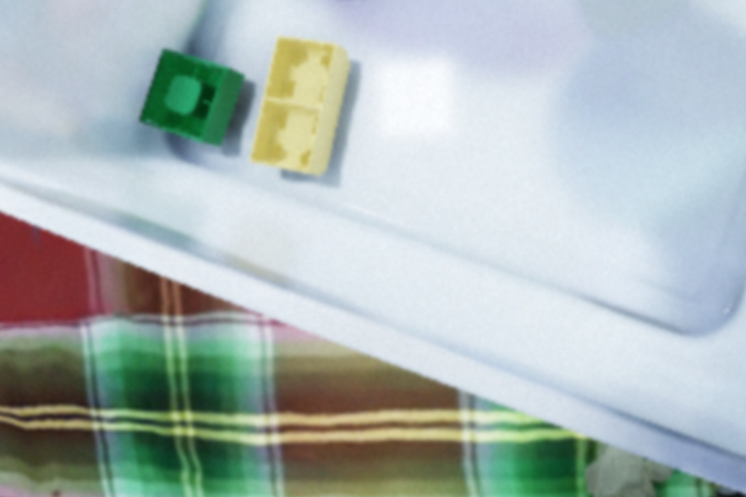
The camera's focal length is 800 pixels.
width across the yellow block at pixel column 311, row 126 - 2.7 cm
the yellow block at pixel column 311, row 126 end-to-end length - 4.6 cm
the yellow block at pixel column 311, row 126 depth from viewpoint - 26.6 cm
